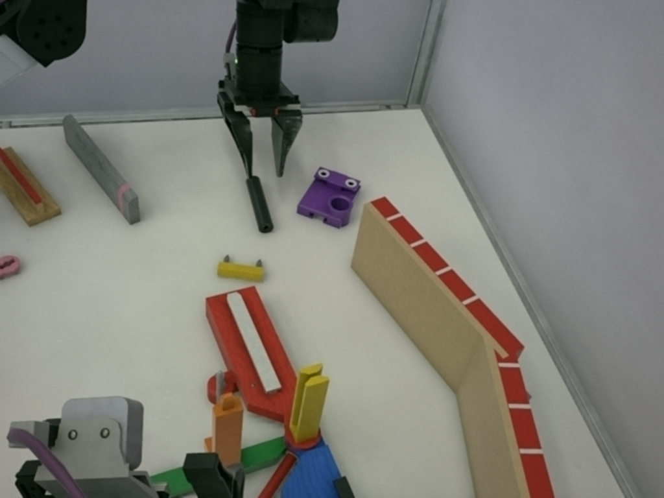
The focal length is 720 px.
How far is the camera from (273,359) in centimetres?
76.0

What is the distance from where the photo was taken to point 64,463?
41.0 centimetres

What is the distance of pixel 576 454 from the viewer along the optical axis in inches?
30.13

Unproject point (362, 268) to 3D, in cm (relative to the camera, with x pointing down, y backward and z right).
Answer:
(2.4, -88.1, 3.7)

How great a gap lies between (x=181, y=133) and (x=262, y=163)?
0.424 ft

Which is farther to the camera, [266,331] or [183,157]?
[183,157]

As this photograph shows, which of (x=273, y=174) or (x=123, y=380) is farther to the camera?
(x=273, y=174)

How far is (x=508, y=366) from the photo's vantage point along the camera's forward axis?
695 millimetres

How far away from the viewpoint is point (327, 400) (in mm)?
772

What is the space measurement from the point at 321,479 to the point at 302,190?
43.3cm

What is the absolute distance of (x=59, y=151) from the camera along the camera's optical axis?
38.72 inches

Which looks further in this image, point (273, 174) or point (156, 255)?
point (273, 174)

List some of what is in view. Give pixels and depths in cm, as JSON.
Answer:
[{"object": "black cylinder", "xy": [259, 193], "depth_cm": 94.7}, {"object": "grey plank", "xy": [75, 131], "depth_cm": 95.2}, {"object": "staple", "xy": [253, 275], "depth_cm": 86.3}, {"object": "long light bar", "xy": [243, 310], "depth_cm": 78.8}, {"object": "orange rectangular post", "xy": [227, 439], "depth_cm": 62.2}, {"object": "purple block", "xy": [338, 200], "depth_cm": 95.4}]

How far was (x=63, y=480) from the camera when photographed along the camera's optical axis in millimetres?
329

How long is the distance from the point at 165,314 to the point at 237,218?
17.8 centimetres

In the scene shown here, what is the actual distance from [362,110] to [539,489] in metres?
0.717

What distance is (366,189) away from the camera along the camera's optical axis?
1.009 meters

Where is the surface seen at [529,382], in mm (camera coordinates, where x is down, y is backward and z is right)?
(152, -820, 225)
